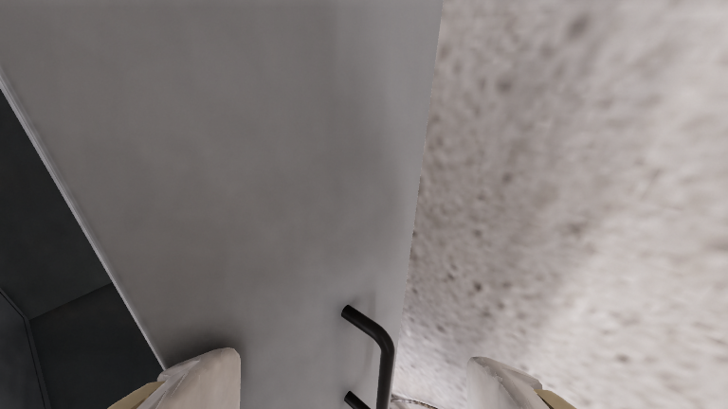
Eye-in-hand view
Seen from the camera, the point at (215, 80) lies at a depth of 2.4 inches.
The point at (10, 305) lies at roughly 17.4 inches from the camera.
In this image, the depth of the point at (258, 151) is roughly 2.9 inches.
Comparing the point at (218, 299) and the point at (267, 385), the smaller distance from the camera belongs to the point at (218, 299).
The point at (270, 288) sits 3.7 inches from the camera.
